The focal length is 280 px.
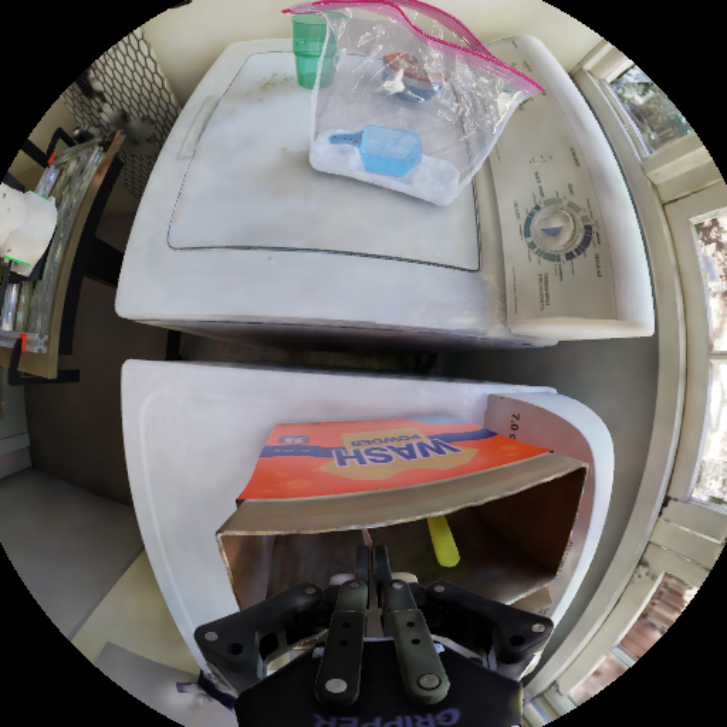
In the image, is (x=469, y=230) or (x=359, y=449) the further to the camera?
(x=469, y=230)

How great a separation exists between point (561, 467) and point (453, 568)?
12.4cm

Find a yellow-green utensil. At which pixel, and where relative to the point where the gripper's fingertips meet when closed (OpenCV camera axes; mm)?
(446, 545), offset (66, 40, 58)

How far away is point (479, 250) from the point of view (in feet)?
1.171

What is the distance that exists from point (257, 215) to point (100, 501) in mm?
1807

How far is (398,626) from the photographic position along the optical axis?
64 mm

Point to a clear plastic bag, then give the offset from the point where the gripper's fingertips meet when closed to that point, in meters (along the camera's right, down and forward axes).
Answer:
[432, 81], offset (0.054, -0.355, 0.008)

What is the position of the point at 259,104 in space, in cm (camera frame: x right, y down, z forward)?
(-17.1, -42.3, 29.2)

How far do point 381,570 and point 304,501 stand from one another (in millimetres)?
55

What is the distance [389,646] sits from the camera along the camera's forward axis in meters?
0.059

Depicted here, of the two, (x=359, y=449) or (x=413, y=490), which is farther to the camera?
(x=359, y=449)

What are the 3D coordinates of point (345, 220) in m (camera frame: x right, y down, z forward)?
(-0.022, -0.181, 0.321)

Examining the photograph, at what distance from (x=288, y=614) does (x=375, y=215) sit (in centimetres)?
38.6

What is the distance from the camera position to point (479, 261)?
356mm

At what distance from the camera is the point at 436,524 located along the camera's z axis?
216 millimetres

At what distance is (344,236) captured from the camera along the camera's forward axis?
32.3cm

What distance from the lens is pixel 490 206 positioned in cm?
35.5

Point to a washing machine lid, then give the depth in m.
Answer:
(252,141), 0.294 m

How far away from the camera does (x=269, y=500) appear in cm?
13.8

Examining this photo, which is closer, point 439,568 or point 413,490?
point 413,490
